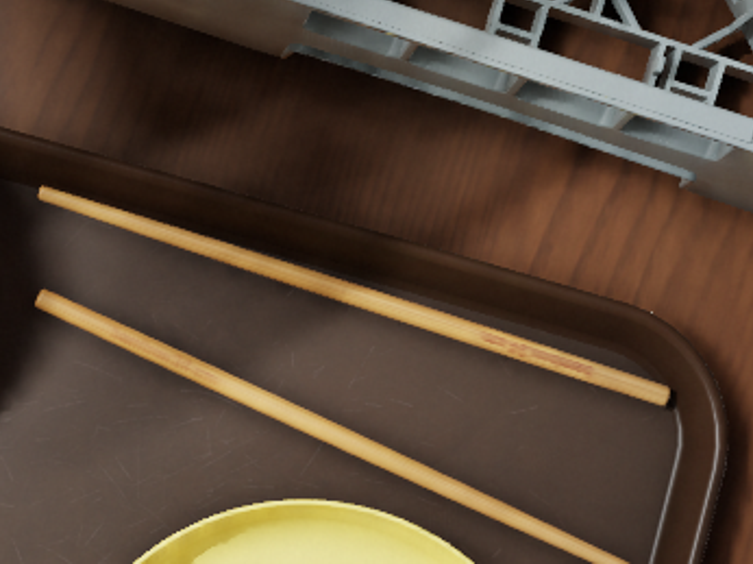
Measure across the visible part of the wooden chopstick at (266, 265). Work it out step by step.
Real span ≈ 23.8 cm
Edges: (39, 192), (670, 397)
Span in pixels = √((670 − 39)² + (397 − 192)²) = 663 px
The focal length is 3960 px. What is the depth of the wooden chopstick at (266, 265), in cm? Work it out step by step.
Depth = focal length × real span ÷ span in pixels = 3960 × 23.8 ÷ 663 = 142.2 cm
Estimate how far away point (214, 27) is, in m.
1.43
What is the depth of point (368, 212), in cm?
143.9
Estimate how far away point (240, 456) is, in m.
1.42
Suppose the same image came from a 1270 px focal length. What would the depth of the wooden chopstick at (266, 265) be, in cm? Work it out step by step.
Depth = focal length × real span ÷ span in pixels = 1270 × 23.8 ÷ 663 = 45.6 cm
